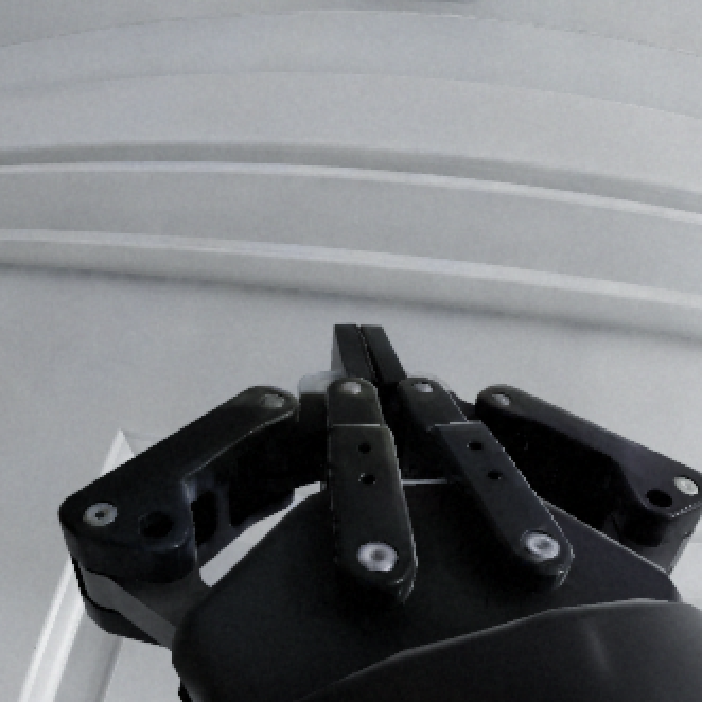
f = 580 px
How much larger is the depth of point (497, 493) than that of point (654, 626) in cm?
4.8
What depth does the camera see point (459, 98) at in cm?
32.0
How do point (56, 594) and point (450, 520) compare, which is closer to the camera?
point (450, 520)
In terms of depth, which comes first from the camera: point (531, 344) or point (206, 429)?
point (206, 429)
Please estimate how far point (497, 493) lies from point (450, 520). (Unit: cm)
1.0
